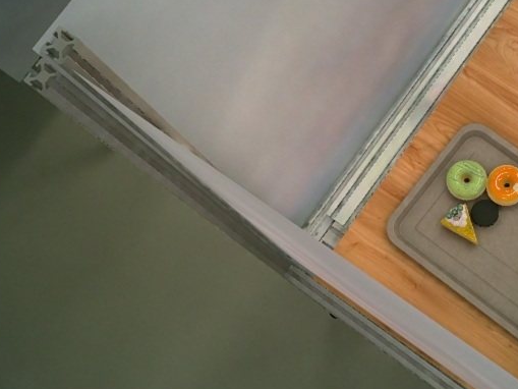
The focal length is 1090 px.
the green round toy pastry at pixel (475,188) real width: 7 cm.
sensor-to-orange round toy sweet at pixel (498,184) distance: 184 cm.
